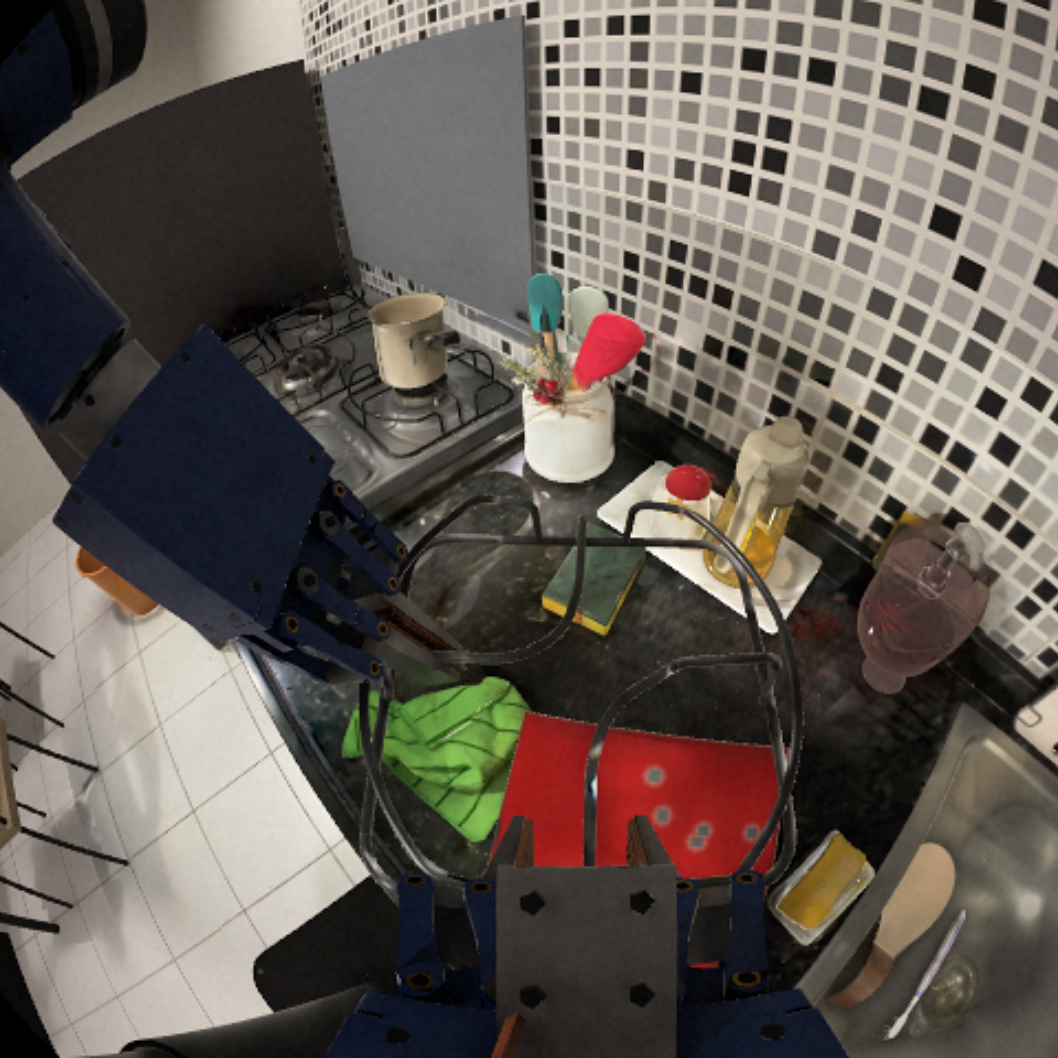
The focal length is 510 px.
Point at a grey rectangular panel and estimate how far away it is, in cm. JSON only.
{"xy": [397, 155], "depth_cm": 68.9}
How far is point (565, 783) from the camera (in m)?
0.340
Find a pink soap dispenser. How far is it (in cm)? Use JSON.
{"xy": [933, 627], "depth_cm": 38.0}
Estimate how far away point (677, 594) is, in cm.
54.7
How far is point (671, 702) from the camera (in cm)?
46.7
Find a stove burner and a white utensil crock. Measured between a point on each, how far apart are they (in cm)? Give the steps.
Stove burner: at (318, 358), depth ≈ 81.0 cm
White utensil crock: at (576, 444), depth ≈ 60.3 cm
Gap in the image plane ≈ 51.3 cm
Depth gap = 81.0 − 60.3 = 20.7 cm
Distance = √(gap in the image plane² + depth gap²) = √(51.3² + 20.7²) = 55.3 cm
